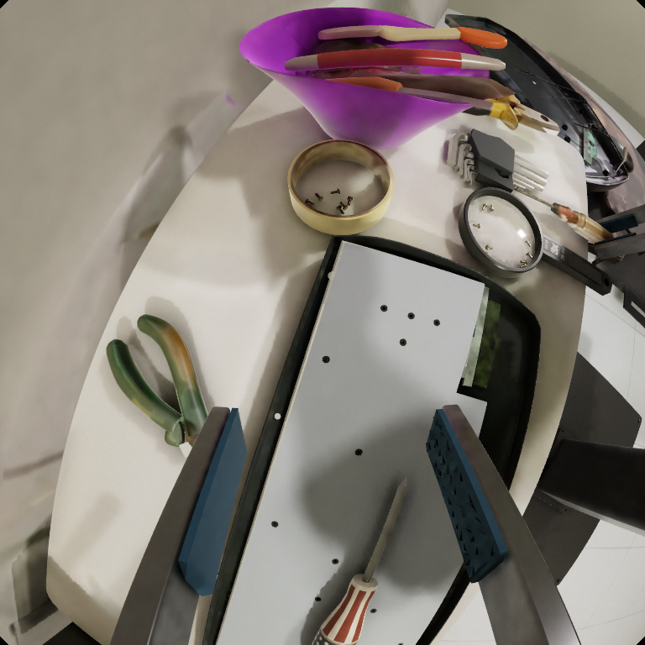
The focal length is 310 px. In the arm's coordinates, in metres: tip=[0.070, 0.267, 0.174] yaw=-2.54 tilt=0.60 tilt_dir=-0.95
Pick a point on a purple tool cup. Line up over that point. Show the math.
Purple tool cup: pixel (354, 86)
Spot straight below the gripper: (331, 410)
Offset right in the image ≈ 0.014 m
Offset up in the image ≈ 0.176 m
Image right, in the arm's axes = (cos(yaw), sin(yaw)) = (cos(-2.54), sin(-2.54)) = (-0.824, -0.566)
Image up, in the arm's axes = (-sin(yaw), cos(yaw)) = (0.566, -0.824)
Move = offset right · image right + offset up · image up = 0.014 · (-0.824, -0.566) + 0.176 · (0.566, -0.824) = (0.088, -0.153) m
New position = tip + move = (0.070, 0.267) + (0.088, -0.153) = (0.158, 0.114) m
Distance to move = √(0.088² + (-0.153)²) = 0.177 m
Lined up already (within 0.02 m)? 0.177 ≥ 0.02, so no
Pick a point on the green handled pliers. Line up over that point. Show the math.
Green handled pliers: pixel (120, 358)
Spot straight below the gripper: (331, 410)
Offset right in the image ≈ -0.160 m
Offset up in the image ≈ 0.031 m
Image right, in the arm's axes = (cos(yaw), sin(yaw)) = (cos(-2.54), sin(-2.54)) = (-0.824, -0.566)
Image up, in the arm's axes = (-sin(yaw), cos(yaw)) = (0.566, -0.824)
Move = offset right · image right + offset up · image up = -0.160 · (-0.824, -0.566) + 0.031 · (0.566, -0.824) = (0.149, 0.065) m
New position = tip + move = (0.070, 0.267) + (0.149, 0.065) = (0.219, 0.332) m
Distance to move = √(0.149² + 0.065²) = 0.163 m
Lined up already (within 0.02 m)? 0.163 ≥ 0.02, so no
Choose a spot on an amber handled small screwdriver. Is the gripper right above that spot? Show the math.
Amber handled small screwdriver: pixel (586, 231)
Spot straight below the gripper: (331, 410)
Offset right in the image ≈ 0.264 m
Offset up in the image ≈ 0.153 m
Image right, in the arm's axes = (cos(yaw), sin(yaw)) = (cos(-2.54), sin(-2.54)) = (-0.824, -0.566)
Image up, in the arm's axes = (-sin(yaw), cos(yaw)) = (0.566, -0.824)
Move = offset right · image right + offset up · image up = 0.264 · (-0.824, -0.566) + 0.153 · (0.566, -0.824) = (-0.131, -0.275) m
New position = tip + move = (0.070, 0.267) + (-0.131, -0.275) = (-0.061, -0.008) m
Distance to move = √((-0.131)² + (-0.275)²) = 0.305 m
Lined up (within 0.02 m)? 0.305 ≥ 0.02, so no
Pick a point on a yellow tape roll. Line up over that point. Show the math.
Yellow tape roll: pixel (368, 159)
Spot straight below the gripper: (331, 410)
Offset right in the image ≈ 0.034 m
Offset up in the image ≈ 0.205 m
Image right, in the arm's axes = (cos(yaw), sin(yaw)) = (cos(-2.54), sin(-2.54)) = (-0.824, -0.566)
Image up, in the arm's axes = (-sin(yaw), cos(yaw)) = (0.566, -0.824)
Move = offset right · image right + offset up · image up = 0.034 · (-0.824, -0.566) + 0.205 · (0.566, -0.824) = (0.088, -0.188) m
New position = tip + move = (0.070, 0.267) + (0.088, -0.188) = (0.158, 0.079) m
Distance to move = √(0.088² + (-0.188)²) = 0.208 m
Lined up already (within 0.02 m)? 0.208 ≥ 0.02, so no
